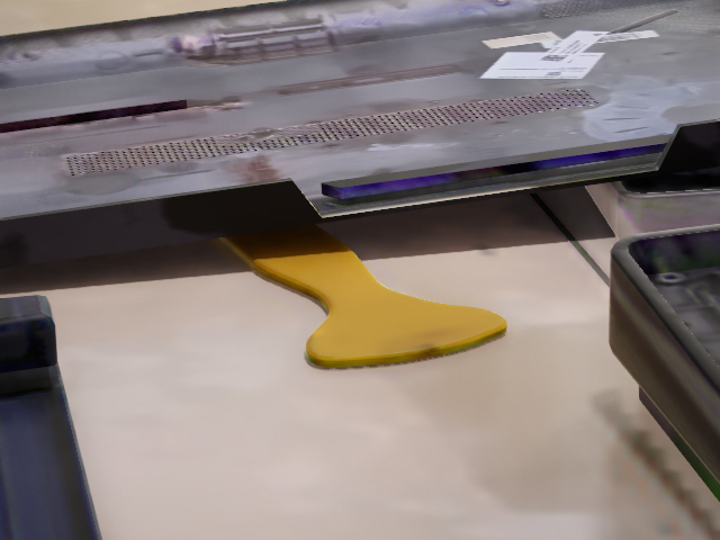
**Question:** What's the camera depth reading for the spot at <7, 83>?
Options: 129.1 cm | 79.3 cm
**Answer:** 79.3 cm

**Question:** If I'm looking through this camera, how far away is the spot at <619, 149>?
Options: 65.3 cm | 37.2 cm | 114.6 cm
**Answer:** 65.3 cm

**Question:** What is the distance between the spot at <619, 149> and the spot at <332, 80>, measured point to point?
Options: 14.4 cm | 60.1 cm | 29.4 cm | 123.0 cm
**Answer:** 14.4 cm

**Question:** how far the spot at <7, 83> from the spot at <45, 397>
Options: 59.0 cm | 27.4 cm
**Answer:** 27.4 cm

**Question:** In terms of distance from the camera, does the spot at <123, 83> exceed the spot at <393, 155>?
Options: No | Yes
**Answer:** Yes

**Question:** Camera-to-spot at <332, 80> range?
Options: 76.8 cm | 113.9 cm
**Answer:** 76.8 cm

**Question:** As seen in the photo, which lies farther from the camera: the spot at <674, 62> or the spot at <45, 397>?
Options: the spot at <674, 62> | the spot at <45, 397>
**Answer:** the spot at <674, 62>

